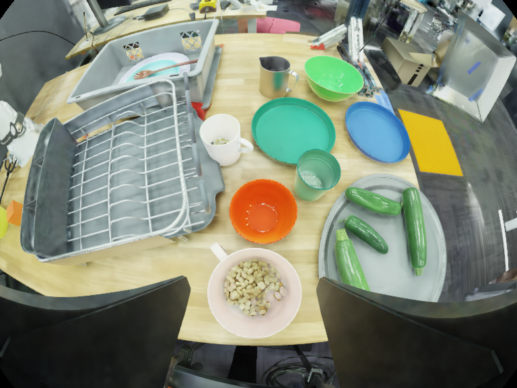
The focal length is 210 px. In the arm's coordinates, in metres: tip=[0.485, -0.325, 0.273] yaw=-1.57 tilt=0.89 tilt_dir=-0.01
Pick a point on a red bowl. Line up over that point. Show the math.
Red bowl: at (255, 199)
Where the gripper would land: (255, 275)
Error right in the picture ≈ -0.001 m
Error up in the picture ≈ 0.136 m
Picture right, in the arm's axes = (cos(yaw), sin(yaw)) = (cos(-1.57), sin(-1.57)) = (0.001, -1.000)
Picture up, in the arm's axes = (-sin(yaw), cos(yaw)) = (1.000, 0.001)
Move = error right × picture right + error up × picture up = -0.001 × (0.001, -1.000) + 0.136 × (1.000, 0.001) = (0.136, 0.001) m
Goal = tip + move = (0.485, -0.325) + (0.136, 0.001) = (0.621, -0.324) m
Length of the move = √(0.136² + 0.001²) = 0.136 m
Lined up before moving (within 0.02 m)? 0.136 ≥ 0.02, so no
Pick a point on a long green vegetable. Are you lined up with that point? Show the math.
Long green vegetable: at (342, 251)
Where the gripper would land: (255, 275)
Error right in the picture ≈ 0.146 m
Error up in the picture ≈ 0.034 m
Picture right, in the arm's axes = (cos(yaw), sin(yaw)) = (cos(-1.57), sin(-1.57)) = (0.001, -1.000)
Picture up, in the arm's axes = (-sin(yaw), cos(yaw)) = (1.000, 0.001)
Move = error right × picture right + error up × picture up = 0.146 × (0.001, -1.000) + 0.034 × (1.000, 0.001) = (0.034, -0.146) m
Goal = tip + move = (0.485, -0.325) + (0.034, -0.146) = (0.519, -0.471) m
Length of the move = √(0.034² + (-0.146)²) = 0.150 m
Lined up (within 0.02 m)? 0.150 ≥ 0.02, so no
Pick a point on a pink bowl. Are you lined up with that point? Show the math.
Pink bowl: at (241, 325)
Where the gripper would land: (255, 275)
Error right in the picture ≈ -0.021 m
Error up in the picture ≈ -0.079 m
Picture right, in the arm's axes = (cos(yaw), sin(yaw)) = (cos(-1.57), sin(-1.57)) = (0.001, -1.000)
Picture up, in the arm's axes = (-sin(yaw), cos(yaw)) = (1.000, 0.001)
Move = error right × picture right + error up × picture up = -0.021 × (0.001, -1.000) + (-0.079) × (1.000, 0.001) = (-0.079, 0.021) m
Goal = tip + move = (0.485, -0.325) + (-0.079, 0.021) = (0.406, -0.304) m
Length of the move = √((-0.079)² + 0.021²) = 0.082 m
Lined up (within 0.02 m)? 0.082 ≥ 0.02, so no
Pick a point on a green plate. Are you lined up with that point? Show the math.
Green plate: at (282, 140)
Where the gripper would land: (255, 275)
Error right in the picture ≈ 0.056 m
Error up in the picture ≈ 0.272 m
Picture right, in the arm's axes = (cos(yaw), sin(yaw)) = (cos(-1.57), sin(-1.57)) = (0.001, -1.000)
Picture up, in the arm's axes = (-sin(yaw), cos(yaw)) = (1.000, 0.001)
Move = error right × picture right + error up × picture up = 0.056 × (0.001, -1.000) + 0.272 × (1.000, 0.001) = (0.272, -0.056) m
Goal = tip + move = (0.485, -0.325) + (0.272, -0.056) = (0.757, -0.381) m
Length of the move = √(0.272² + (-0.056)²) = 0.278 m
Lined up (within 0.02 m)? 0.278 ≥ 0.02, so no
